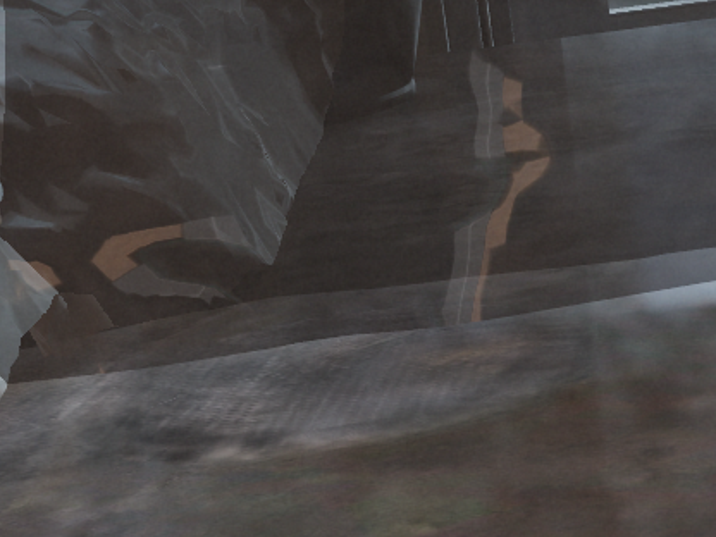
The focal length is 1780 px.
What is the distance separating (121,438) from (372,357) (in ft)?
0.112

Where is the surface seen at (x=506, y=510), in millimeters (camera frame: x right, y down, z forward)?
(13, 21, 158)

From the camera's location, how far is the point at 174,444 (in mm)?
194

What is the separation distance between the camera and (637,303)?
22.5 centimetres

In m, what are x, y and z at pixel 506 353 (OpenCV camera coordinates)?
(0.018, 0.010, 0.210)

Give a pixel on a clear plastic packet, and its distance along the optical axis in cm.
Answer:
[613,42], 19.0 cm

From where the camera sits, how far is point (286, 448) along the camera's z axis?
0.186m

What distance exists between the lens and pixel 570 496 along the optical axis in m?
0.159

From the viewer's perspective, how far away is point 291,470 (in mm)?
179

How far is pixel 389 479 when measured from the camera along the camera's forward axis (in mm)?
171

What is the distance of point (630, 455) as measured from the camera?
0.549 ft

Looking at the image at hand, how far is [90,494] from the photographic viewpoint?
0.181 m
